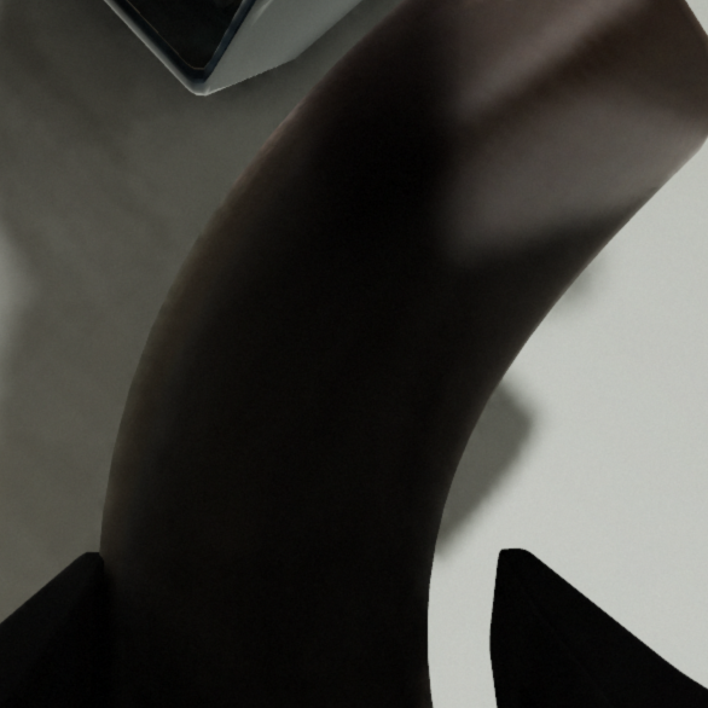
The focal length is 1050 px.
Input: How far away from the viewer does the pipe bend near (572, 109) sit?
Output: Its depth is about 0.108 m.
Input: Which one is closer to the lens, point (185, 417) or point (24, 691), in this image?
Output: Pretty sure it's point (24, 691).
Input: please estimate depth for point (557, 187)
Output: It's about 0.108 m away.
